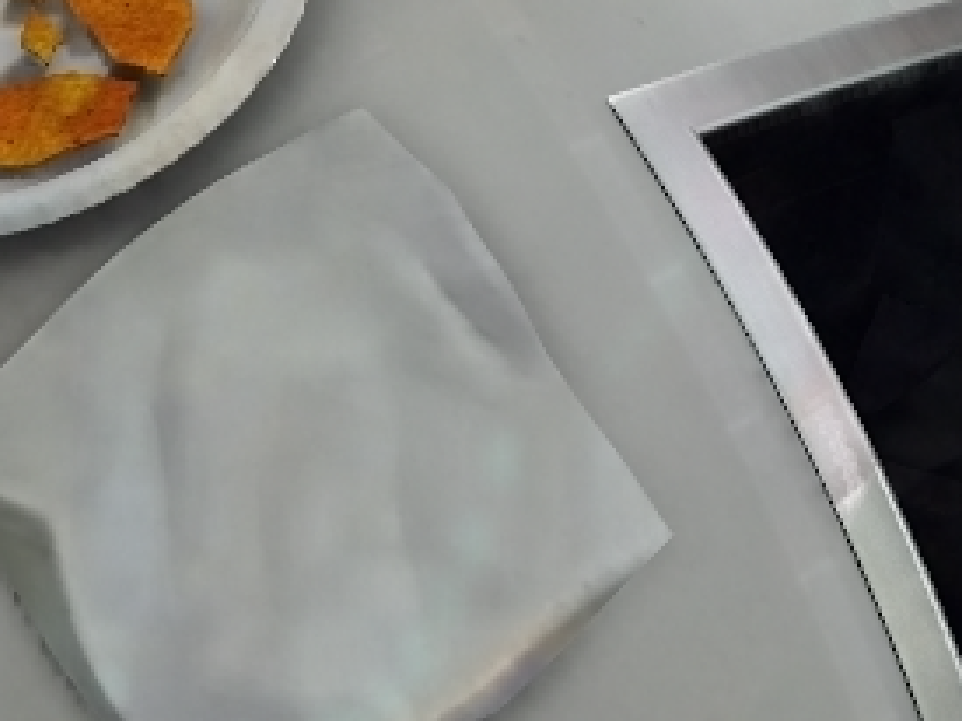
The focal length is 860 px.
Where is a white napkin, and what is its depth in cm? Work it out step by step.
Pixel: (274, 362)
Endpoints: (49, 644), (534, 331)
Size in the image = √((534 − 49)² + (644 − 331)²) = 577 px
Actual size ≈ 12.5 cm
Depth = focal length × actual size / size in the image = 860 × 12.5 / 577 = 18.6 cm
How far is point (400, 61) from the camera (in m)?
0.199
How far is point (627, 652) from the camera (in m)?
0.179
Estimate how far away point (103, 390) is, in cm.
18.1
